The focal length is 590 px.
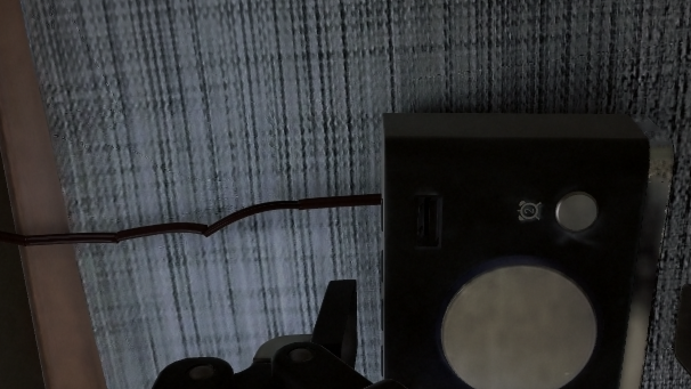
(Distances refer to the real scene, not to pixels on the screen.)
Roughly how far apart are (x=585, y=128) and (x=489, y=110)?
0.156 ft

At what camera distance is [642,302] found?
146 millimetres

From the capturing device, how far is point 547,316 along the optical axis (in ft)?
0.479

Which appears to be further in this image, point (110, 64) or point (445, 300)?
point (110, 64)

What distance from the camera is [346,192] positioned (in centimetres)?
21.4

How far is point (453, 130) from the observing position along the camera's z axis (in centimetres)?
15.7

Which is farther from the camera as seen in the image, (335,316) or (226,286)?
(226,286)

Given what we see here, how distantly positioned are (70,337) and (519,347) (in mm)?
185

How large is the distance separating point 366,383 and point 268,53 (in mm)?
133

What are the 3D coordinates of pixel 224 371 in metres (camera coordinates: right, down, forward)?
(-0.023, 0.033, 0.109)

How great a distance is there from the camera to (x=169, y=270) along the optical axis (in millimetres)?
228

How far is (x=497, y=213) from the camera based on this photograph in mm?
143

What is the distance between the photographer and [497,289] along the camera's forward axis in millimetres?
145

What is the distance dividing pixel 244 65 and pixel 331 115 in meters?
0.034

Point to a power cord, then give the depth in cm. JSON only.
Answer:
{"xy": [43, 238], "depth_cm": 22.8}

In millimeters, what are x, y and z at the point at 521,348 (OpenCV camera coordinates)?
(45, 40, 149)

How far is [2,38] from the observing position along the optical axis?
213 mm

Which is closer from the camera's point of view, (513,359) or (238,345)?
(513,359)
